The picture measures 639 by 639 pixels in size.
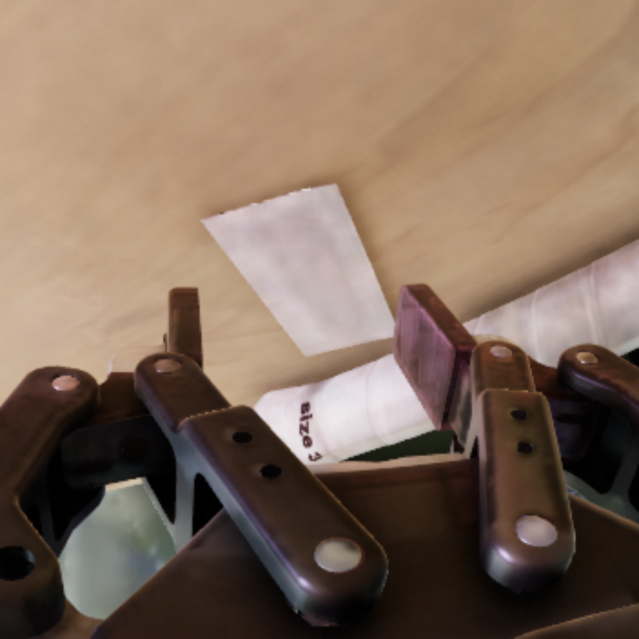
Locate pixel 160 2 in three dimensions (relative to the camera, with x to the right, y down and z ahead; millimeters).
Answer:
(-28, -57, 106)

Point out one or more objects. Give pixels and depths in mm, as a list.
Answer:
- bandage strip (322, 244): 180 mm

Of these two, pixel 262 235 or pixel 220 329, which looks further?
pixel 220 329

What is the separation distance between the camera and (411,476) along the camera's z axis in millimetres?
101

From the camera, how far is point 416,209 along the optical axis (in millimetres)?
176

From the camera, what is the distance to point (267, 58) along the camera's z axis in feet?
0.402

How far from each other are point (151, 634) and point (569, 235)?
174mm

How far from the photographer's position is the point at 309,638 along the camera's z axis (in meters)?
0.072

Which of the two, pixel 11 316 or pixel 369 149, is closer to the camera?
pixel 369 149

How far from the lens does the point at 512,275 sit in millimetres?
218

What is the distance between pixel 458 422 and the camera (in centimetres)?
14.2

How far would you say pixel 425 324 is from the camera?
0.514 ft

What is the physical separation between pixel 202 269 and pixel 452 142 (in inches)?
3.14

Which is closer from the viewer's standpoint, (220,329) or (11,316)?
(11,316)

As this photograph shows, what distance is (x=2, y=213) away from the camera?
0.504 ft

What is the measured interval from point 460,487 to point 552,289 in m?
0.136

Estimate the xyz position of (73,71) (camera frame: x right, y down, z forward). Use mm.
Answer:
(-48, -48, 117)

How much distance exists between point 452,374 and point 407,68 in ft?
0.214
